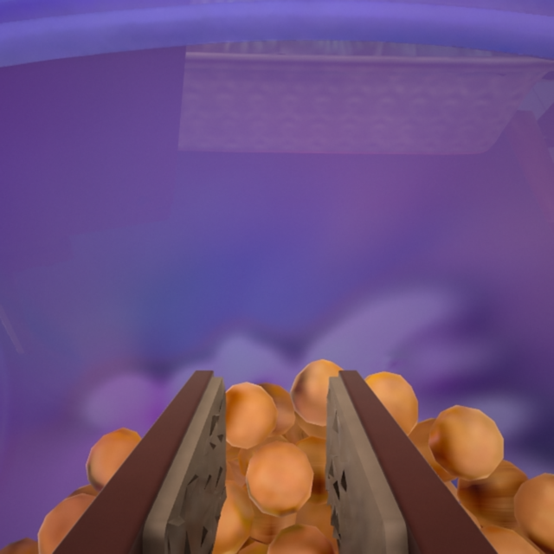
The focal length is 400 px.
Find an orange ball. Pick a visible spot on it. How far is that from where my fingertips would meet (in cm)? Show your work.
Where the fingertips would meet: at (276, 432), depth ≈ 7.5 cm
Orange ball: at (286, 468), depth ≈ 9.6 cm
Ahead = object depth − fingertip depth = 9.6 − 7.5 = 2.1 cm
Right of the fingertips ≈ 0.2 cm
Down from the fingertips ≈ 1.7 cm
Total distance = √(ahead² + right² + down²) = √(2.1² + 0.2² + 1.7²) = 2.7 cm
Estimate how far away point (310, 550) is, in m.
0.089
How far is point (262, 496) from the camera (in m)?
0.095
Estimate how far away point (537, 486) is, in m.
0.091
